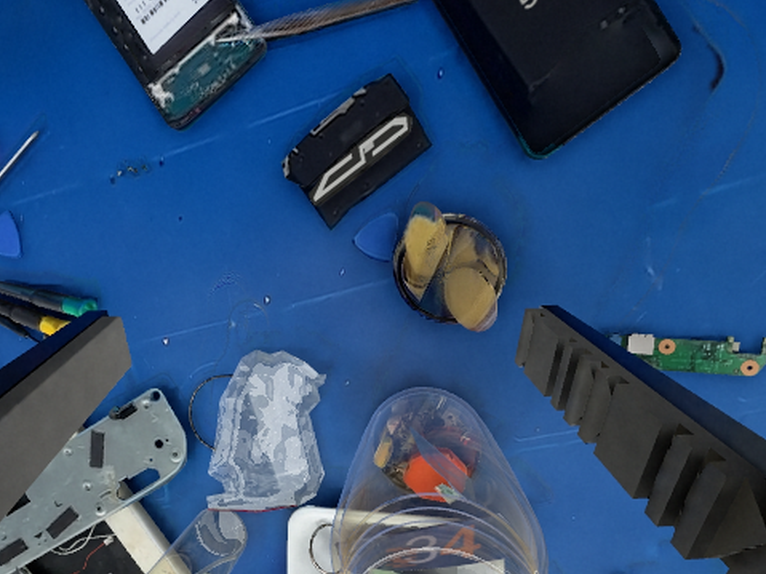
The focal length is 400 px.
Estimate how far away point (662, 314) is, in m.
0.222
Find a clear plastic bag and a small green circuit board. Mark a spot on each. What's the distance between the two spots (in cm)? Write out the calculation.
Clear plastic bag: pixel (263, 410), depth ≈ 25.1 cm
Small green circuit board: pixel (690, 362), depth ≈ 21.8 cm
Offset in the image plane ≈ 24.4 cm
Depth offset = 25.1 - 21.8 = 3.3 cm
Total distance = √(offset in the image plane² + depth offset²) = √(24.4² + 3.3²) = 24.6 cm
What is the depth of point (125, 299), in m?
0.277
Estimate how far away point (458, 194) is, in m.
0.234
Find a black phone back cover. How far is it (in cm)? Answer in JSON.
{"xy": [562, 55], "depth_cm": 21.7}
